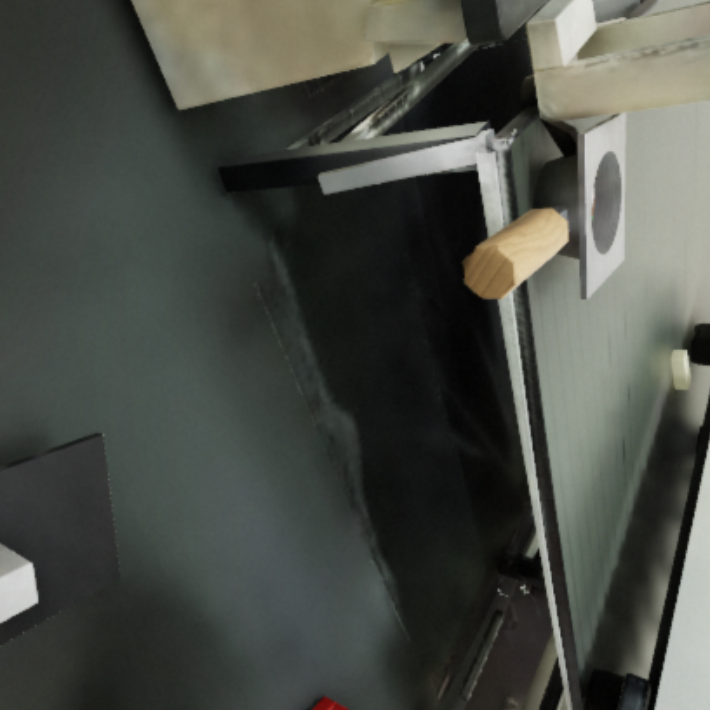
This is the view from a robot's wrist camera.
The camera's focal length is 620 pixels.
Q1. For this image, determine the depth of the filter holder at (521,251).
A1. 21.3 cm

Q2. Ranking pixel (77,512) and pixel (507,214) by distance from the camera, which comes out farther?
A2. Pixel (507,214)

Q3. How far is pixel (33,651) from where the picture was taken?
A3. 26.1 cm

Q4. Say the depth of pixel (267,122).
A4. 36.3 cm

